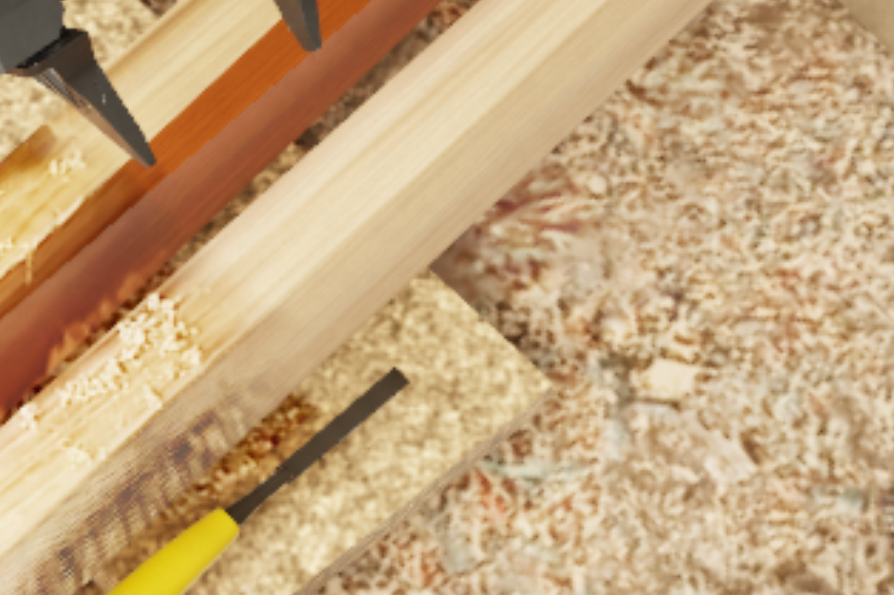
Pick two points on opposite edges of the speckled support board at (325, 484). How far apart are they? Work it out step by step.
Physical size: about 8.9 cm
Endpoints: (264, 418), (378, 541)
Size in the image = sqrt((378 - 264)^2 + (541 - 418)^2) = 168 px
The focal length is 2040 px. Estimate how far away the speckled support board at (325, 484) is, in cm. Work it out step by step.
Depth = focal length * physical size / size in the image = 2040 * 8.9 / 168 = 108.1 cm
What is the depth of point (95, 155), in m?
0.945
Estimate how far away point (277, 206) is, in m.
0.944
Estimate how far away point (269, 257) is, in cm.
93.5
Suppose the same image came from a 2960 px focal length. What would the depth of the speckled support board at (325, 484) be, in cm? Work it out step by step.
Depth = focal length * physical size / size in the image = 2960 * 8.9 / 168 = 156.8 cm
